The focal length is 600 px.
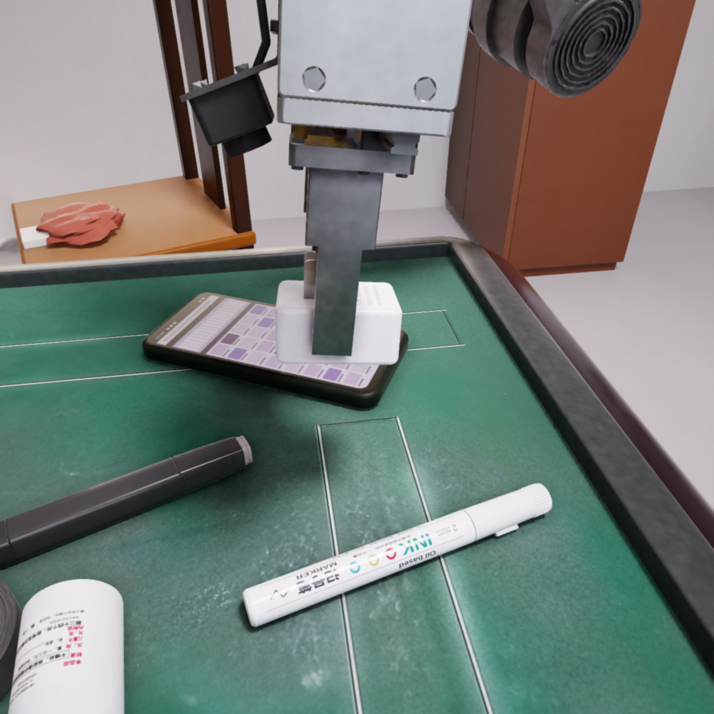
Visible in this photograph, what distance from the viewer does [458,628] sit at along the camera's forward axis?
9.40 inches

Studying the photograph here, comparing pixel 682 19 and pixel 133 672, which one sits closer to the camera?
pixel 133 672

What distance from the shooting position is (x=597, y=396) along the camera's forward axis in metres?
0.351

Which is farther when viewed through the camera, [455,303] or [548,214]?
[548,214]

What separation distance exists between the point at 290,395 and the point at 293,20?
0.249 m

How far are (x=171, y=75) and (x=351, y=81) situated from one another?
1356 mm

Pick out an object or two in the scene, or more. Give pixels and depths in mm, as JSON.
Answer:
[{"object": "white paint marker", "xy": [347, 573], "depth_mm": 244}, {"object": "black marker", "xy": [85, 505], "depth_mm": 271}]

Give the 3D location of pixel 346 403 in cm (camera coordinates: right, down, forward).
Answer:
(-0.6, 2.7, 34.8)

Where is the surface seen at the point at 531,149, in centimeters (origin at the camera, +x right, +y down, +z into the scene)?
(53.2, -63.4, 181.8)

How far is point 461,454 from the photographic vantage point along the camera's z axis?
31.9 centimetres

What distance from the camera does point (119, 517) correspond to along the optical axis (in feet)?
0.919

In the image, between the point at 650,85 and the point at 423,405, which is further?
the point at 650,85

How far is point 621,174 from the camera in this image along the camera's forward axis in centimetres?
191.2

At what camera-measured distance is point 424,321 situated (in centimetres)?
43.0

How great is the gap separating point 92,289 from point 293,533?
29.7 cm

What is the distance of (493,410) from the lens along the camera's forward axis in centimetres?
34.9

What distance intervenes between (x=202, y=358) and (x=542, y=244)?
1.835 meters

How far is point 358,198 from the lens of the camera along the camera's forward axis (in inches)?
7.84
